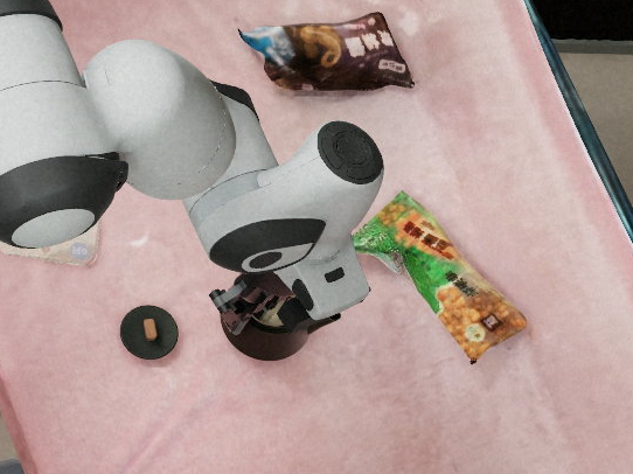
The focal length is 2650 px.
Q: quick check: the dark brown snack bag at 354,56 or the surface at 161,96 closer to cam?
A: the surface at 161,96
Q: Compare the depth of the dark lid at 148,327 and the surface at 71,127. Which is farther?
A: the dark lid at 148,327
Q: what is distance of the surface at 347,78 to the camera
A: approximately 2.88 metres
Q: Compute the depth of the surface at 293,213 in camera coordinates.
A: approximately 2.42 metres
Q: Find the real distance, not the image one, between the surface at 71,127 and the surface at 347,78.
A: approximately 0.85 metres
Q: Give the 3D distance separating the dark brown snack bag at 354,56 and the dark lid at 148,327.
A: approximately 0.39 metres
